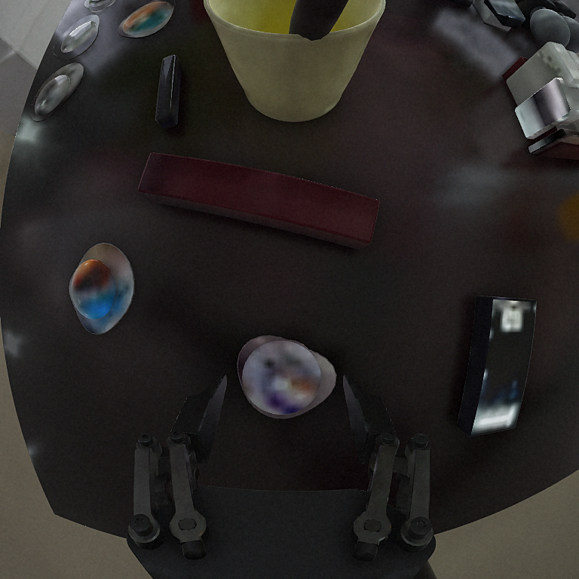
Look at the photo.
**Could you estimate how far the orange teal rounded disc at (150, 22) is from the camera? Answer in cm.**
18.3 cm from the camera.

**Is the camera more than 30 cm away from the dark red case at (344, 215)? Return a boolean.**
false

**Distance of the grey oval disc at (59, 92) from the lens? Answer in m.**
0.183 m.

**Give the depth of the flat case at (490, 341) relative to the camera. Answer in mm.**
172 mm, roughly.

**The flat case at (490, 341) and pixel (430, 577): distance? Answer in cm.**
It's about 28.1 cm.

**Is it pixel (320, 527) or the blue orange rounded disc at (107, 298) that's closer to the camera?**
It's pixel (320, 527).

